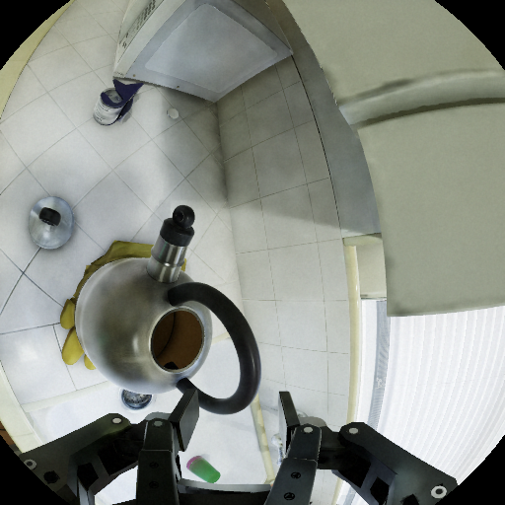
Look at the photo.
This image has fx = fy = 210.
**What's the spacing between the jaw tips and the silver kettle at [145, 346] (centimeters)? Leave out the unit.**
11.7

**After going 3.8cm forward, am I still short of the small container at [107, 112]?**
yes

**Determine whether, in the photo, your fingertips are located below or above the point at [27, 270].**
below

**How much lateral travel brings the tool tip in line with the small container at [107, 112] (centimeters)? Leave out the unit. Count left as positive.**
22.8

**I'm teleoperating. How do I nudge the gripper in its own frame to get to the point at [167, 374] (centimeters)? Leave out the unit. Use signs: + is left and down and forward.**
[8.4, 2.8, 8.7]

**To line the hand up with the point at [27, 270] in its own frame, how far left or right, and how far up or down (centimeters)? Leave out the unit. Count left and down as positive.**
[29.7, -7.6]

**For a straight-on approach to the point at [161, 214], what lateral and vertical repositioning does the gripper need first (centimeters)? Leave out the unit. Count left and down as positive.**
[15.7, -19.2]

